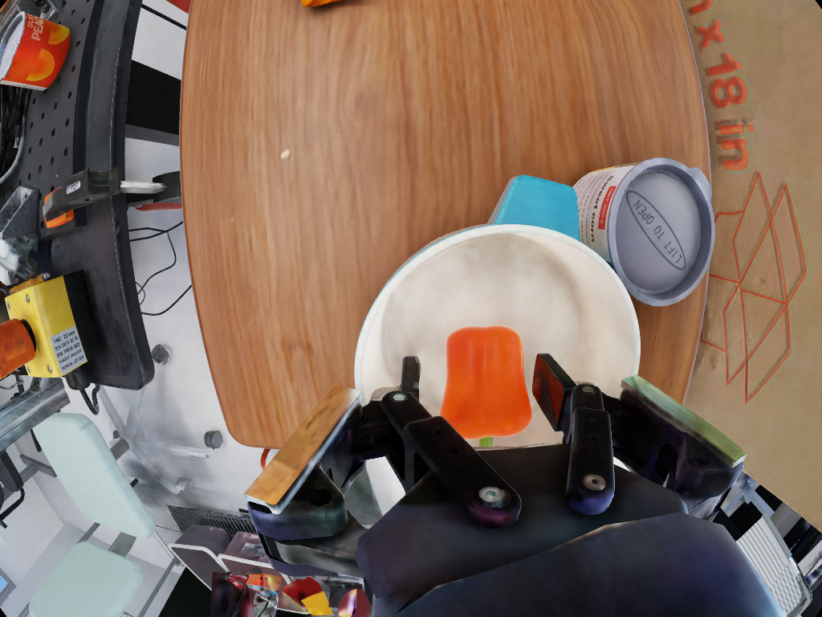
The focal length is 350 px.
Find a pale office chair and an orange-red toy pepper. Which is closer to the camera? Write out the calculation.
Pale office chair: at (78, 438), depth: about 60.4 cm
Orange-red toy pepper: at (484, 377), depth: about 15.3 cm
Depths: 15.3 < 60.4
Answer: orange-red toy pepper
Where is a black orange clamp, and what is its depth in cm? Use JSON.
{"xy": [99, 188], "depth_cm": 15.0}
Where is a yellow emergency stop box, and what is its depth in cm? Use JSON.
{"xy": [57, 312], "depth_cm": 16.8}
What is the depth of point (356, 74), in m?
0.158
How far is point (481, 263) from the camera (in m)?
0.180
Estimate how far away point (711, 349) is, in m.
0.202
